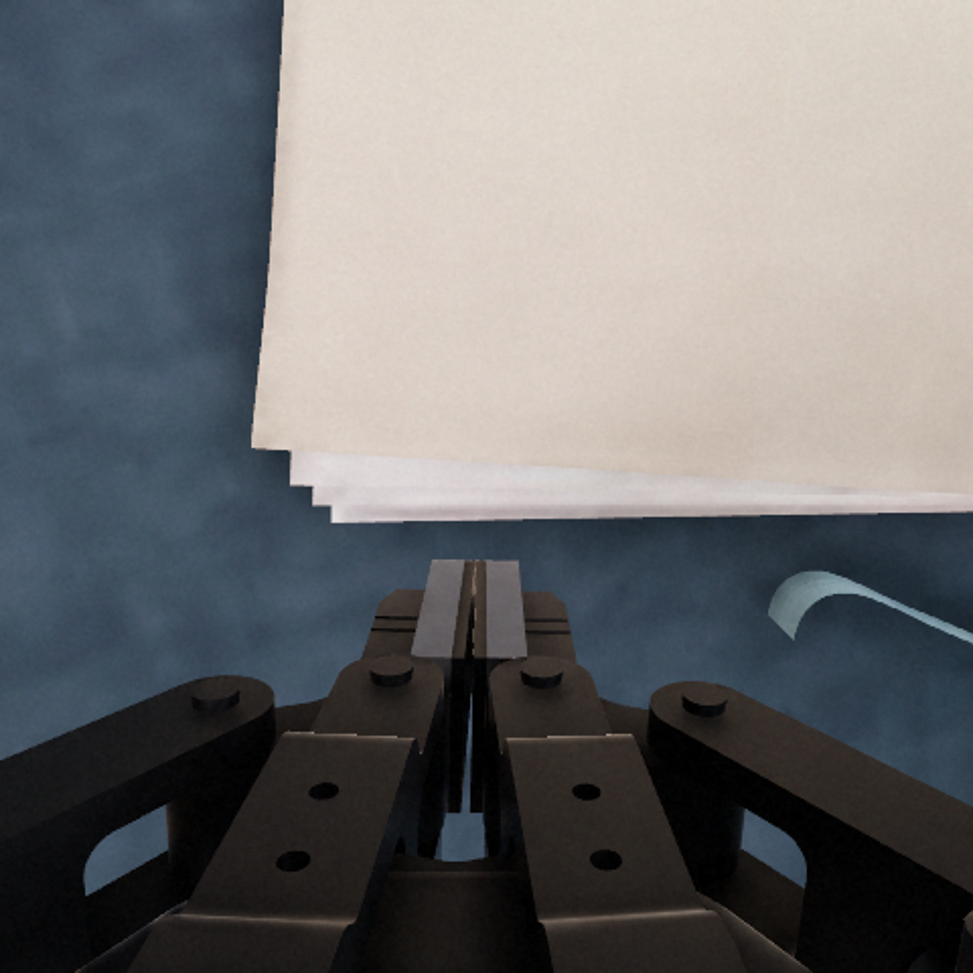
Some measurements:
the point at x=830, y=25 target offset from the gripper tips:
Right 69 mm, up 96 mm, forward 60 mm
the light blue bent strip forward separation from the gripper tips along the approach axis:
47 mm
the light blue bent strip lateral side vs the fingertips:
Right
